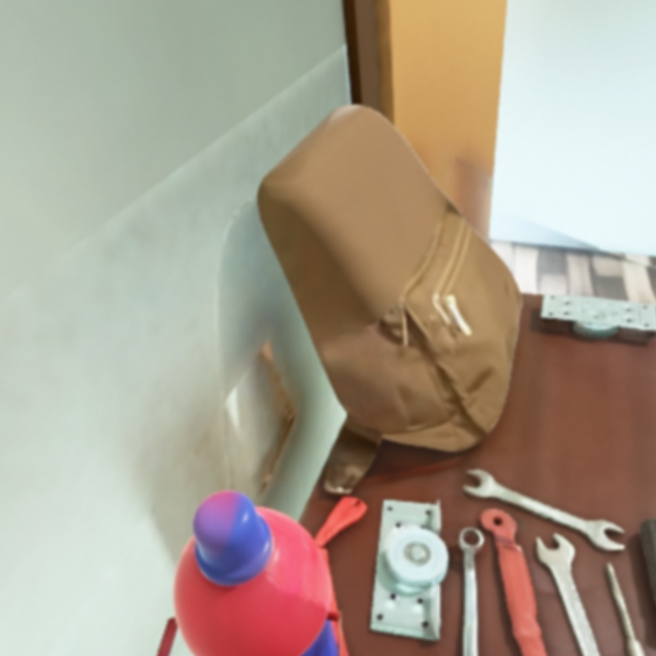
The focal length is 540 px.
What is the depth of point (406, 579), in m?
0.424
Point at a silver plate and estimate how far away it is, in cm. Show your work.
Position in the image: (421, 555)
Endpoints: (404, 635), (418, 504)
Size in the image = √((418 - 404)² + (635 - 504)²) = 132 px
Actual size ≈ 11.0 cm
Distance from the camera = focal length · actual size / size in the image = 540 · 11.0 / 132 = 45.0 cm
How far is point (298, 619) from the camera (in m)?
0.256
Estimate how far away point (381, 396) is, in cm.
49.2
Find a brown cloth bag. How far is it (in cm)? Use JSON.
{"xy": [347, 235], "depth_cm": 44.4}
